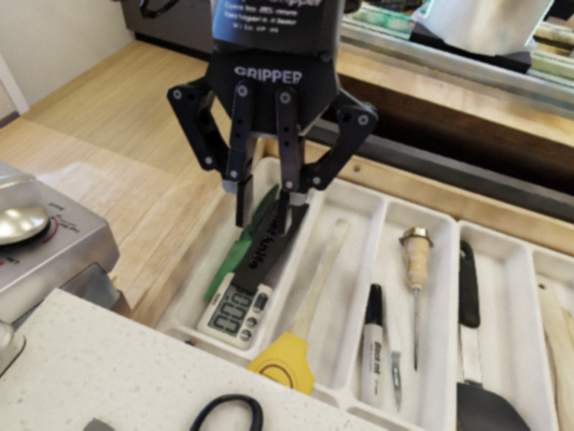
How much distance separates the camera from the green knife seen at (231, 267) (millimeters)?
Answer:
413 mm
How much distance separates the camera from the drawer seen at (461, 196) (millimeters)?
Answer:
447 mm
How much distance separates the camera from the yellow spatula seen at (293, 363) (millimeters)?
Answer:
308 mm
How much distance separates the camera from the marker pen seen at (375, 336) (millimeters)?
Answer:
373 mm
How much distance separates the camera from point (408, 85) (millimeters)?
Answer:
497 mm
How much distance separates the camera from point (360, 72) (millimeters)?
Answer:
503 mm
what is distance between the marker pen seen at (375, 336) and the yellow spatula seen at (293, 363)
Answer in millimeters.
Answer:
112 mm
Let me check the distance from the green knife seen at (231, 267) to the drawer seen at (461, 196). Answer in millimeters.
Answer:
312 mm
